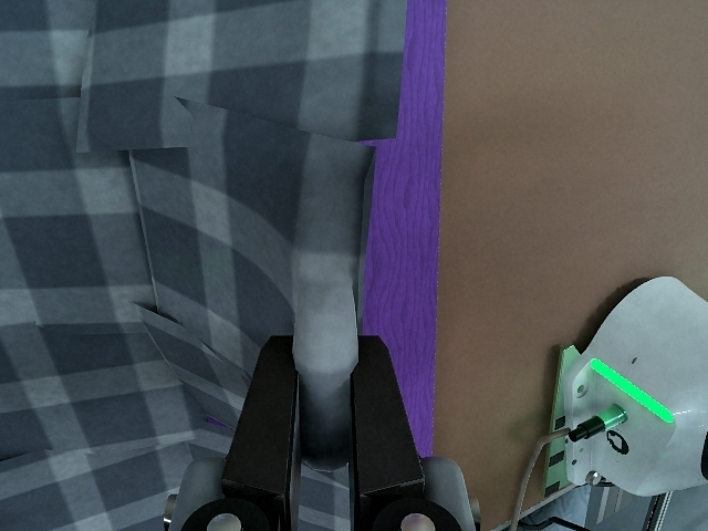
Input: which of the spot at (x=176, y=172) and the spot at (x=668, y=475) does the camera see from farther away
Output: spot at (x=668, y=475)
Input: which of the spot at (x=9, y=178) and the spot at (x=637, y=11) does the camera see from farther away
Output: spot at (x=637, y=11)
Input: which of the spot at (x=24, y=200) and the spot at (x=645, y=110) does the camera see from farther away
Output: spot at (x=645, y=110)
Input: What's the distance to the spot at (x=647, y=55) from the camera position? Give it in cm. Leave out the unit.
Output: 44.2
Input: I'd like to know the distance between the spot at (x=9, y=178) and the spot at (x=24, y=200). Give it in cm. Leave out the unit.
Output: 0.8
